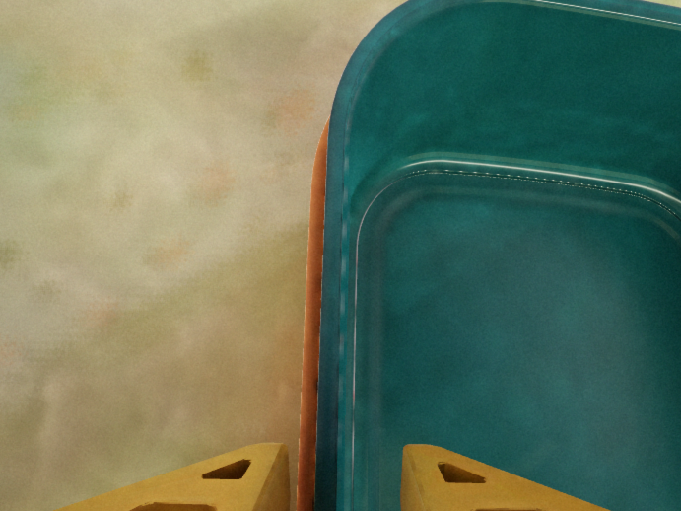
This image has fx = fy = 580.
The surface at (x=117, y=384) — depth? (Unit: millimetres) 174 millimetres
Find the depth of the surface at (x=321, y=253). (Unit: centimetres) 12.7 centimetres
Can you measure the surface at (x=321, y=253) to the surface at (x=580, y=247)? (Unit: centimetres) 10.6 centimetres
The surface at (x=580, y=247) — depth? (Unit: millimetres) 191 millimetres
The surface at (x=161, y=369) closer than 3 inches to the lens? No
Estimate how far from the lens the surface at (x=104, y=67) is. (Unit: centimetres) 20.9 centimetres
